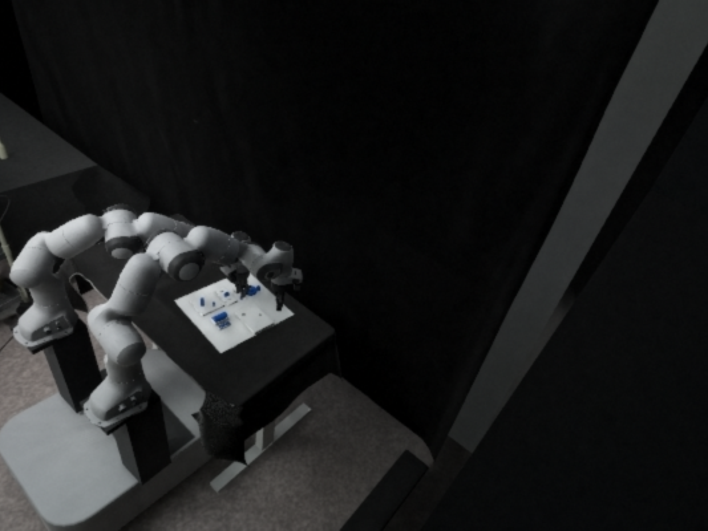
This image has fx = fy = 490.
Which would the camera see as farther away: the white task board at [253, 319] or pixel [274, 465]?
A) the white task board at [253, 319] B) pixel [274, 465]
Answer:
B) pixel [274, 465]
Could you estimate how far pixel [401, 510] is from the camera?
A) 2.5 meters B) 1.2 meters C) 0.5 meters D) 5.3 meters
Answer:
A) 2.5 meters
Work out how far pixel [35, 420] is from the camera's viewpoint.
A) 2.3 meters B) 3.6 meters
Answer:
A) 2.3 meters
